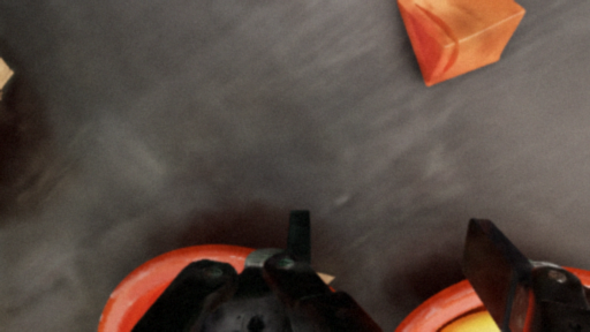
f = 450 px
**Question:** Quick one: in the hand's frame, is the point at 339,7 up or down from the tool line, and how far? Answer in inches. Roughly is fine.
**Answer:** Move the gripper 3 inches up.

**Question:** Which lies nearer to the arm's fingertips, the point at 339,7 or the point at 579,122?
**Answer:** Looks like the point at 339,7.

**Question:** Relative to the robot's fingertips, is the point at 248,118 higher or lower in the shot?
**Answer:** The point at 248,118 is higher in the shot.

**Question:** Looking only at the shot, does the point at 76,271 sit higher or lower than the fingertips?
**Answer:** In the shot, the point at 76,271 appears lower than the fingertips.

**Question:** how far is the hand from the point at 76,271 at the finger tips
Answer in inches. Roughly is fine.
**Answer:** Close to 10 inches.

